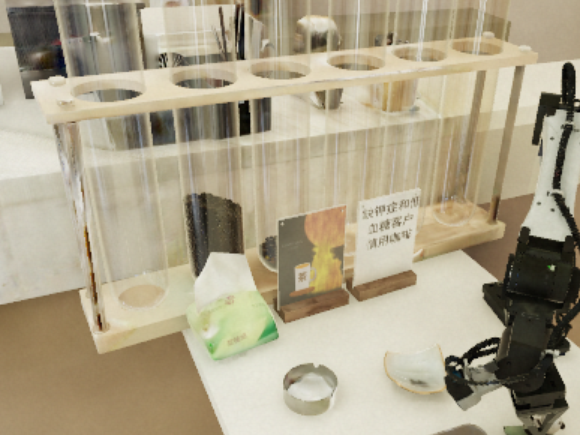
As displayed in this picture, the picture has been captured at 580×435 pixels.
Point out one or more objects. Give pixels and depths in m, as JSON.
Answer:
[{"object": "light wooden rack", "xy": [438, 236], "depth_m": 1.309}, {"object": "sign holder", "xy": [304, 293], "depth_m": 1.130}]

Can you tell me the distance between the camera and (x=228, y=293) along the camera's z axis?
3.454 feet

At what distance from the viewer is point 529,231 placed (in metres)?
0.73

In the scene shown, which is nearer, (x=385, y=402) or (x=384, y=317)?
(x=385, y=402)

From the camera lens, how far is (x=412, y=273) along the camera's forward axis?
120.5 cm

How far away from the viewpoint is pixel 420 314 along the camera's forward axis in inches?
44.59

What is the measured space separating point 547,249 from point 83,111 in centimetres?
62.1

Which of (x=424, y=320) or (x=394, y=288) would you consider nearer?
(x=424, y=320)

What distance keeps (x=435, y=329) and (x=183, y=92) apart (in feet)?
1.88

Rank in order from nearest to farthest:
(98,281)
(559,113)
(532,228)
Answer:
(532,228) → (559,113) → (98,281)

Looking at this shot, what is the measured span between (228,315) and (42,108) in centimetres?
40.0

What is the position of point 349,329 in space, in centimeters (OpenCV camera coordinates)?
(10.6, 19.5, 109.9)

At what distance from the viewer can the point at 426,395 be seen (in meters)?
0.96

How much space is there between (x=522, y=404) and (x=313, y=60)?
646mm

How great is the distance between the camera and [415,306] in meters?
1.15

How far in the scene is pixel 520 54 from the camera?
1163 millimetres

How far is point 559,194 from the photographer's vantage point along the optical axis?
2.394ft

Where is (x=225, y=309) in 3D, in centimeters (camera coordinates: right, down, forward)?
(-10.0, 14.8, 102.9)
